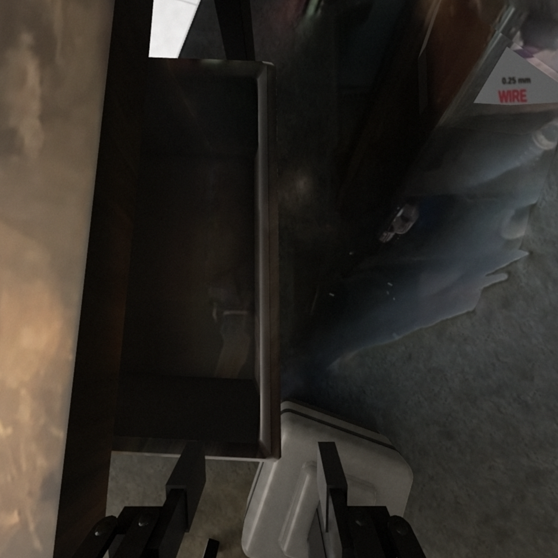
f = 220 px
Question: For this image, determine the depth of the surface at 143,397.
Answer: 21.8 cm

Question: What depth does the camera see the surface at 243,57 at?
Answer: 54.7 cm

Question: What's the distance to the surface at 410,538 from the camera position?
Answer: 5.5 cm

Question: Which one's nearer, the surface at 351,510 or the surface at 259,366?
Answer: the surface at 351,510

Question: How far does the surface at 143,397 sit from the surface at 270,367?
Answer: 15.3 cm

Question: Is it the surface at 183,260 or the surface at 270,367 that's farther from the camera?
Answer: the surface at 183,260

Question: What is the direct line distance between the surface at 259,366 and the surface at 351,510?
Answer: 18.9 cm

